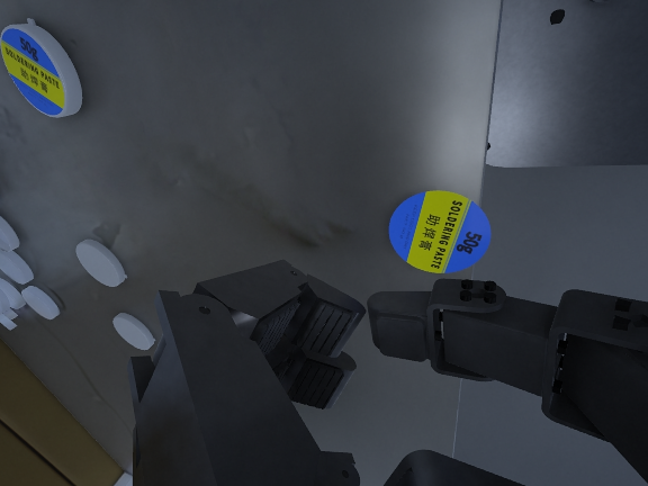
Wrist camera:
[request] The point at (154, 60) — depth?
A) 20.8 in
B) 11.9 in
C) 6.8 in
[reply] C
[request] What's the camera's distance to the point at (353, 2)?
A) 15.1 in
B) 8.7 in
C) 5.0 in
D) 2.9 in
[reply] C
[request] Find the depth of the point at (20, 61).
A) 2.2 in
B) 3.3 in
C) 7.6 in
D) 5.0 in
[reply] C
